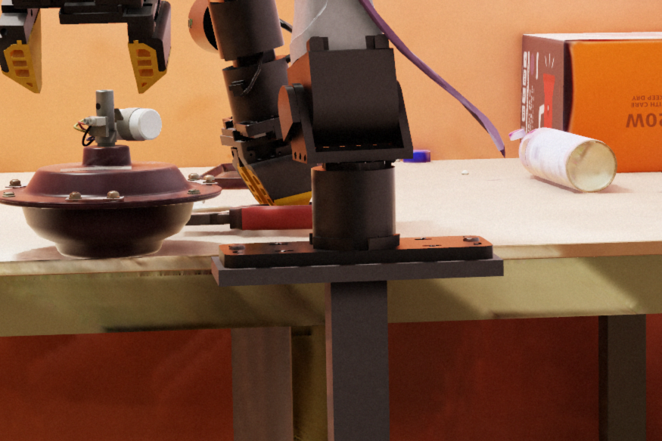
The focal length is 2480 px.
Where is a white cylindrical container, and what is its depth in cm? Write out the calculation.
Location: (579, 167)
Opposite edges: (563, 185), (579, 135)
Size in pixels = √((579 - 563)² + (185 - 135)²) = 52 px
Actual size ≈ 5.3 cm
Distance = focal length × actual size / size in pixels = 2480 × 5.3 / 52 = 252.8 cm
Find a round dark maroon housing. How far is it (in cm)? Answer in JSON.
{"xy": [104, 193], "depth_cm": 193.2}
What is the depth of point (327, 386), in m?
1.878
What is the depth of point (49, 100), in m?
2.752
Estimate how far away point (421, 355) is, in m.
2.829
